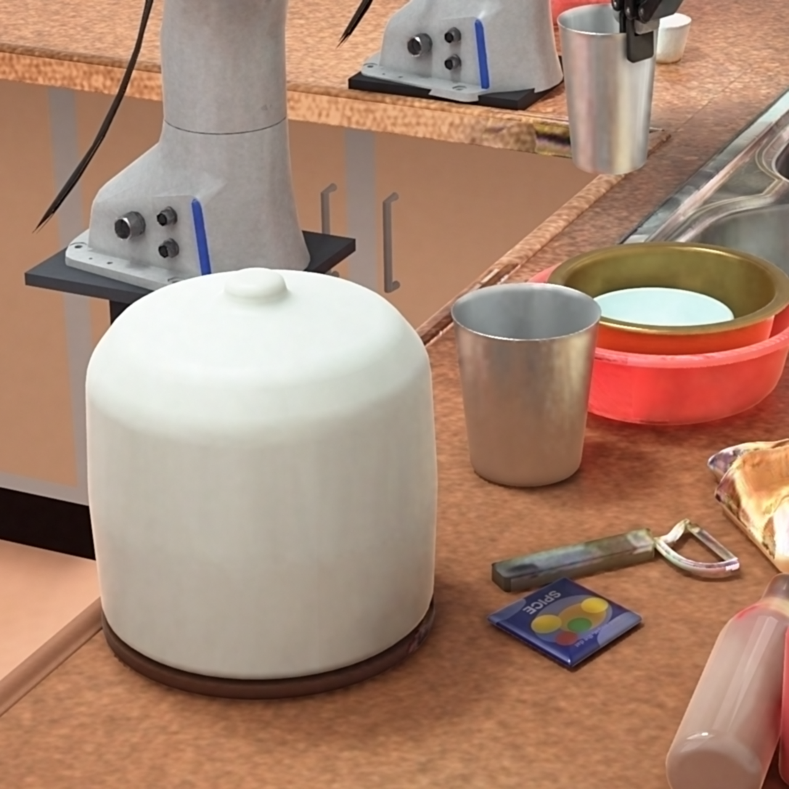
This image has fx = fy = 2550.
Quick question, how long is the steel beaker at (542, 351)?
0.16 m
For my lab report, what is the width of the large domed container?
0.23 m
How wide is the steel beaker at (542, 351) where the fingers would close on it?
0.10 m
